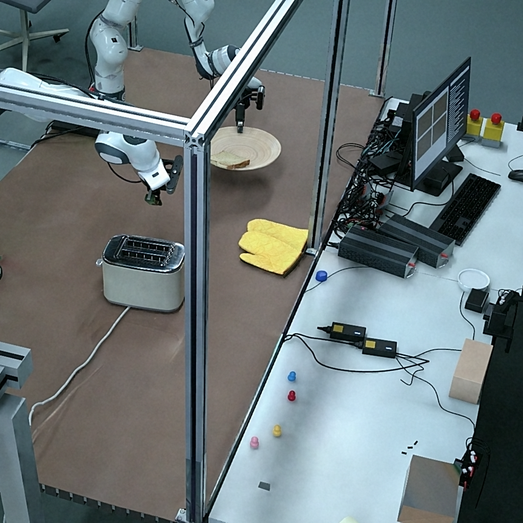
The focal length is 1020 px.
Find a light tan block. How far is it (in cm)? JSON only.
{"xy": [479, 358], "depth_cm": 301.1}
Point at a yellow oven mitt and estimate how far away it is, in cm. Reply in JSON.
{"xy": [263, 244], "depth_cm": 347.4}
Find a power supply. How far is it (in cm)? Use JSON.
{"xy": [389, 248], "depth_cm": 346.0}
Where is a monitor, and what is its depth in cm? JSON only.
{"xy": [427, 137], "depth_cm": 364.6}
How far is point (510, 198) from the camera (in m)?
3.844
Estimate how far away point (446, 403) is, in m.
2.986
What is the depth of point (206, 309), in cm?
215.7
